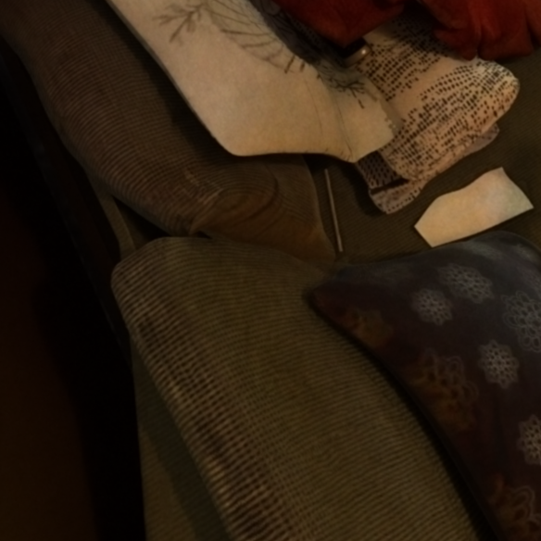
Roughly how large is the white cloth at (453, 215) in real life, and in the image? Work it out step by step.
Actual size ≈ 18.4 cm
Endpoints: (418, 232), (517, 186)
Size in the image = √((517 - 418)² + (232 - 186)²) = 109 px
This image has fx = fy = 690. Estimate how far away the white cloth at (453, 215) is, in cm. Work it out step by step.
Distance from the camera = focal length × actual size / size in the image = 690 × 18.4 / 109 = 116.5 cm
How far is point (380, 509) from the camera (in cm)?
66.0
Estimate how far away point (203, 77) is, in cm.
79.0
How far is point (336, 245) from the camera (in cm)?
116.0
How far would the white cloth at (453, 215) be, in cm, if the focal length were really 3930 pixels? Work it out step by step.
Distance from the camera = focal length × actual size / size in the image = 3930 × 18.4 / 109 = 663.4 cm
